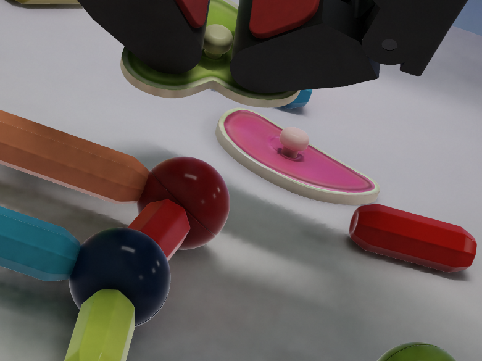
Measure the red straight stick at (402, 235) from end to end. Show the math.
Actual size ~ 5.3 cm
Opposite edges: (350, 221), (475, 255)
Size in the image = sqrt((475 - 350)**2 + (255 - 221)**2) = 130 px
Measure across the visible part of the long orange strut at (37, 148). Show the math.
Actual size ~ 1.9 cm
Opposite edges: (28, 173), (45, 126)
Size in the image = sqrt((45 - 28)**2 + (173 - 126)**2) = 50 px
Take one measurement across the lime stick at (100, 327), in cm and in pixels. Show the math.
Actual size ~ 1.9 cm
Opposite edges: (76, 321), (132, 336)
Size in the image = sqrt((132 - 76)**2 + (336 - 321)**2) = 58 px
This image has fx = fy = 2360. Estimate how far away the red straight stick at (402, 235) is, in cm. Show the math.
Depth = focal length * actual size / size in the image = 2360 * 5.3 / 130 = 96.2 cm
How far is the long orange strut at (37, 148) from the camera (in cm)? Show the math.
Depth = focal length * actual size / size in the image = 2360 * 1.9 / 50 = 89.7 cm
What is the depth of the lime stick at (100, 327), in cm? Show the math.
Depth = focal length * actual size / size in the image = 2360 * 1.9 / 58 = 77.3 cm
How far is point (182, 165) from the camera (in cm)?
88.9
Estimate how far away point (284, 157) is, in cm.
101.5
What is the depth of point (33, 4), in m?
1.103
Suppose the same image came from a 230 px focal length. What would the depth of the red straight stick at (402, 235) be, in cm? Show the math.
Depth = focal length * actual size / size in the image = 230 * 5.3 / 130 = 9.4 cm
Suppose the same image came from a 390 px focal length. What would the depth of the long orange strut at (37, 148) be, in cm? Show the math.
Depth = focal length * actual size / size in the image = 390 * 1.9 / 50 = 14.8 cm
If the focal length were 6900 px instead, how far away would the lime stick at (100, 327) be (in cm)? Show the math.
Depth = focal length * actual size / size in the image = 6900 * 1.9 / 58 = 226.0 cm
